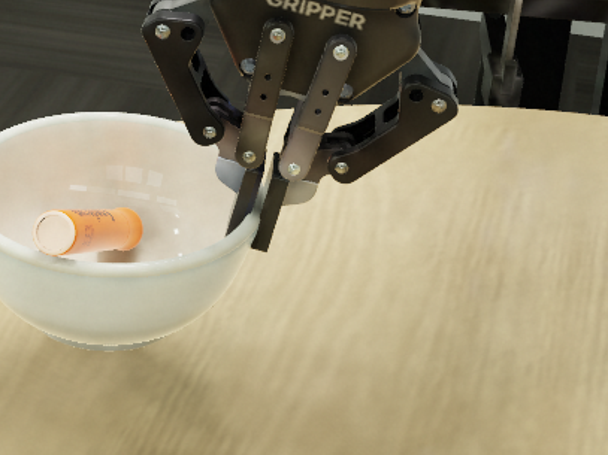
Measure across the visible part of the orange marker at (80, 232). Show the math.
Physical size: about 1.8 cm
Edge pixels: (78, 209), (82, 253)
Apparent size = sqrt((82 - 78)^2 + (253 - 209)^2) = 44 px
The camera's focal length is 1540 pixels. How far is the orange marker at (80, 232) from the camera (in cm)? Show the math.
Depth = focal length * physical size / apparent size = 1540 * 1.8 / 44 = 63.0 cm
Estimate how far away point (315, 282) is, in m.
0.77
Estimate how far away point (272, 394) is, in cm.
68.7
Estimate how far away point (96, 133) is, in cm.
70.7
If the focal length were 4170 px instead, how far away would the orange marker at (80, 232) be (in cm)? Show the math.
Depth = focal length * physical size / apparent size = 4170 * 1.8 / 44 = 170.6 cm
